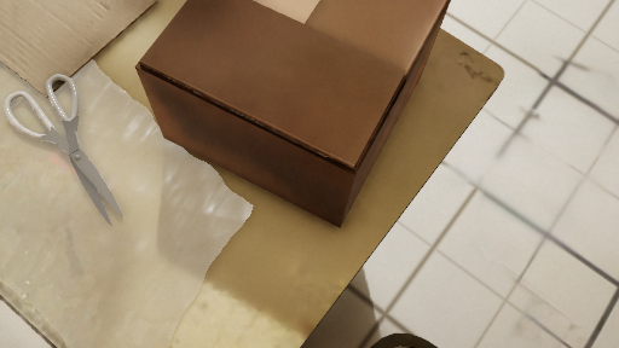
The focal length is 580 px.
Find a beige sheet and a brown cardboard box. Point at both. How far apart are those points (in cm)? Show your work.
Beige sheet: pixel (102, 262), depth ≈ 63.4 cm
Brown cardboard box: pixel (267, 61), depth ≈ 55.8 cm
Offset in the image plane ≈ 27.8 cm
Depth offset = 63.4 - 55.8 = 7.6 cm
Distance = √(offset in the image plane² + depth offset²) = √(27.8² + 7.6²) = 28.8 cm
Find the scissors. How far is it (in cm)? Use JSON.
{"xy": [87, 175], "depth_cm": 66.6}
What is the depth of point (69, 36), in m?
0.743
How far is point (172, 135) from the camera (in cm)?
67.4
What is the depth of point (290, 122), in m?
0.534
